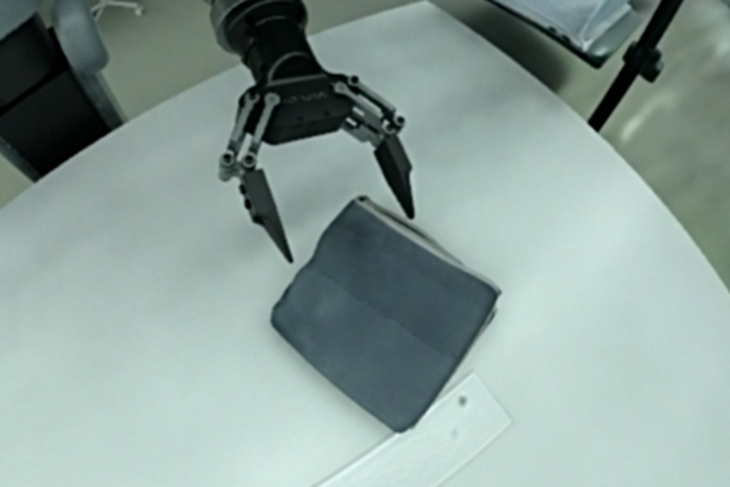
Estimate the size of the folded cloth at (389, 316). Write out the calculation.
Actual size ~ 17.2 cm
Opposite edges: (310, 258), (458, 367)
Size in pixels = sqrt((458 - 310)**2 + (367 - 258)**2) = 184 px
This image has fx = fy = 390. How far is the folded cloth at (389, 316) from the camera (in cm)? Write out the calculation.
Depth = focal length * actual size / size in pixels = 390 * 17.2 / 184 = 36.5 cm
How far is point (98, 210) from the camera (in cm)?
44.8
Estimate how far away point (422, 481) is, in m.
0.32
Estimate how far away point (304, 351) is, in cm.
35.0
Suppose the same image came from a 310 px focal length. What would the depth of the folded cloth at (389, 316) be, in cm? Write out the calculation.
Depth = focal length * actual size / size in pixels = 310 * 17.2 / 184 = 29.0 cm
